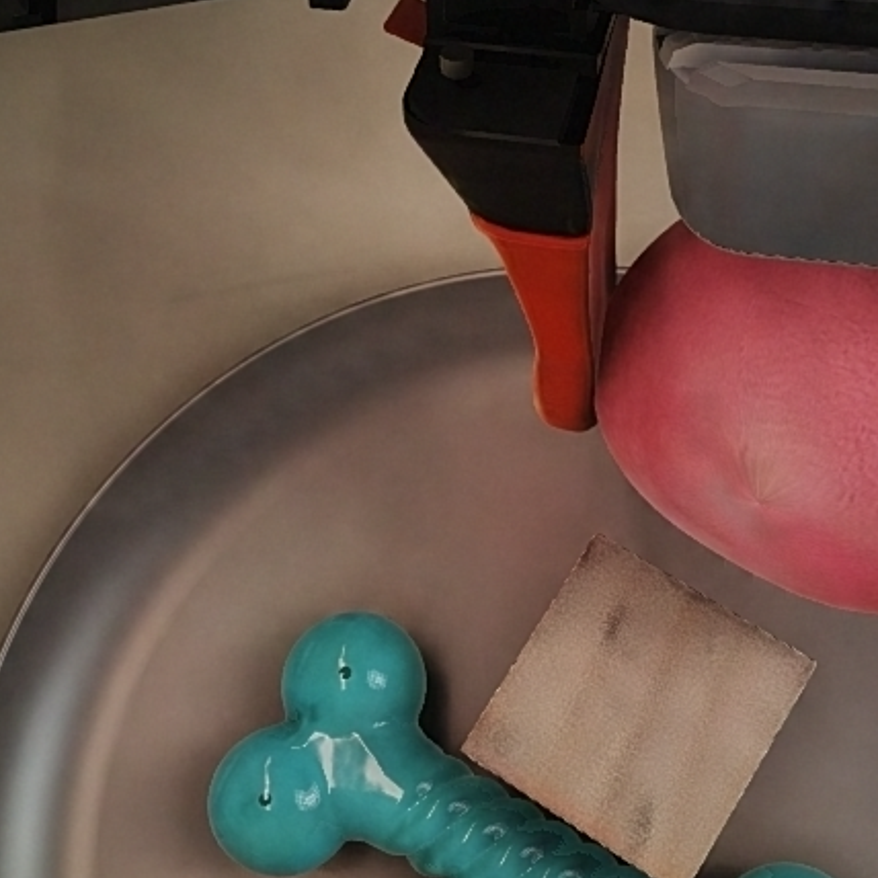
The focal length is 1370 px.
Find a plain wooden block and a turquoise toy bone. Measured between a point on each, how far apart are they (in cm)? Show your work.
Plain wooden block: at (616, 727), depth ~ 25.1 cm
Turquoise toy bone: at (398, 782), depth ~ 27.5 cm
Difference in the image plane ~ 4.4 cm
Depth difference = 27.5 - 25.1 = 2.4 cm
Straight-line distance = sqrt(difference in the image plane**2 + depth difference**2) = sqrt(4.4**2 + 2.4**2) = 5.0 cm
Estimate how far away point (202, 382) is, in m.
0.34
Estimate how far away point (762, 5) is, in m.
0.09
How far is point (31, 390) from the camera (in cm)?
34.1
